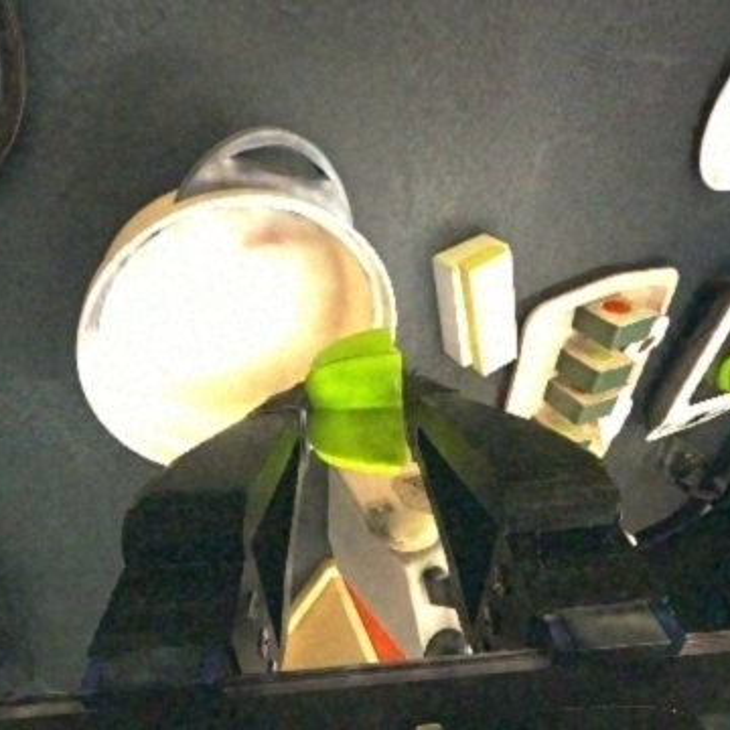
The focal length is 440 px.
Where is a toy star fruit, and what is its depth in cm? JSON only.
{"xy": [345, 420], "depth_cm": 12.5}
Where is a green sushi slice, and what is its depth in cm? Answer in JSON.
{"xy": [599, 361], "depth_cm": 31.7}
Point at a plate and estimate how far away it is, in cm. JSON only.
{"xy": [728, 140], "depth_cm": 29.1}
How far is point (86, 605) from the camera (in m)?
0.276
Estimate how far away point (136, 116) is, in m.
0.158
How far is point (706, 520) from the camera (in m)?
0.735
